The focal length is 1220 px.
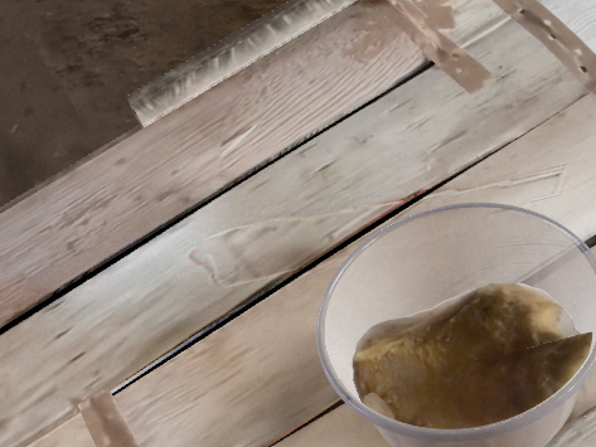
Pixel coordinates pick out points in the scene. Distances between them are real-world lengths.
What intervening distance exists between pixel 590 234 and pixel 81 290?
0.261m

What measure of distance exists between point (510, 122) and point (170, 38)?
62.02 inches

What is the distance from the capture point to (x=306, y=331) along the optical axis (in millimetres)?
587

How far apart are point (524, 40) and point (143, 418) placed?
0.952 ft

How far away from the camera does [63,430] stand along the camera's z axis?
584mm

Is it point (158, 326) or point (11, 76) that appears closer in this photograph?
point (158, 326)

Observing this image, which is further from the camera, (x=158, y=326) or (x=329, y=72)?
(x=329, y=72)

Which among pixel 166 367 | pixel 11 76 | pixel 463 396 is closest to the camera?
pixel 463 396

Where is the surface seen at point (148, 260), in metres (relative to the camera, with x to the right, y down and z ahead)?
(-0.079, 0.019, 0.639)

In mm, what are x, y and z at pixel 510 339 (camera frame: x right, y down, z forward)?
(88, 48, 504)

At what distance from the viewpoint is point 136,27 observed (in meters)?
2.202

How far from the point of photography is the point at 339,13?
2.367 feet

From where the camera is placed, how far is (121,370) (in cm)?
59.9

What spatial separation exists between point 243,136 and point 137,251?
8.9 cm

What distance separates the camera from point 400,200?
62.1 centimetres

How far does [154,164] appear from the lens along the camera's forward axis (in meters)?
0.681

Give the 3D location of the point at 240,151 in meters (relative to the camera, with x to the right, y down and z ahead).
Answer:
(-0.032, -0.039, 0.669)

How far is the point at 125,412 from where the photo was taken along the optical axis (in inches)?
23.06

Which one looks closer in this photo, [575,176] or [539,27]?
[575,176]

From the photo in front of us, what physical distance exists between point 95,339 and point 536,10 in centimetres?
30.1

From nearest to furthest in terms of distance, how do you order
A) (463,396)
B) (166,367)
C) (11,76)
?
1. (463,396)
2. (166,367)
3. (11,76)

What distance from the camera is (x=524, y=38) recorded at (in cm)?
66.9

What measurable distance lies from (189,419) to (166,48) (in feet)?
5.326
